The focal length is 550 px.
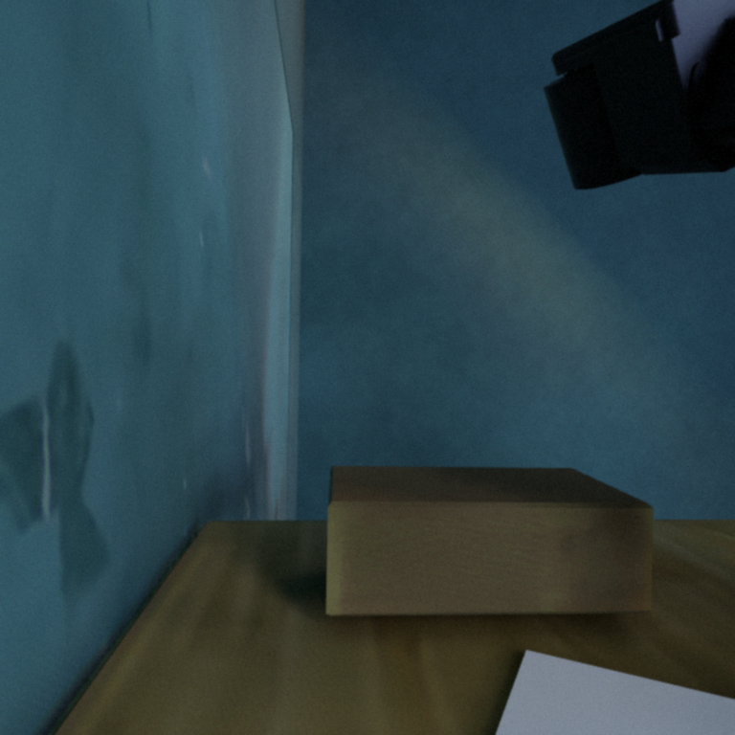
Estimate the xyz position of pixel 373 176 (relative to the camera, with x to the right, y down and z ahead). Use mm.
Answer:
(22, -668, 1927)

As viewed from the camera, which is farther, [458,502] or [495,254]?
[495,254]

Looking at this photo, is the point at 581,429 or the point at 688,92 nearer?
the point at 688,92

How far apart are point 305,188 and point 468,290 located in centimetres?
67.3

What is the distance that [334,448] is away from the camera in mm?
1929

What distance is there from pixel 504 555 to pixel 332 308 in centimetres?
170.9

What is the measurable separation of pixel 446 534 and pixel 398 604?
38 mm

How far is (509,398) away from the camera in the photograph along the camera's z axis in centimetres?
197.5

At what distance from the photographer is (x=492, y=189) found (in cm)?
196.0

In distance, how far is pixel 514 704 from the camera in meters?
0.192

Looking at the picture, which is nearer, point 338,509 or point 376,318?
point 338,509

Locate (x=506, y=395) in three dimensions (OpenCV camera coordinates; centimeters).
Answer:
(50.0, 10.1, 197.4)

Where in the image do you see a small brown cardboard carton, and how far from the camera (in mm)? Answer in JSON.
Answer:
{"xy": [535, 529], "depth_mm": 248}

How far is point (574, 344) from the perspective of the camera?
1.991 metres

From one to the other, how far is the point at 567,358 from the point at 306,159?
1162 millimetres

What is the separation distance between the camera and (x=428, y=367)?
6.401 ft

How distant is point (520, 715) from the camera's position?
0.186 metres

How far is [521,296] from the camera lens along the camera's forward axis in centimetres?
197.3
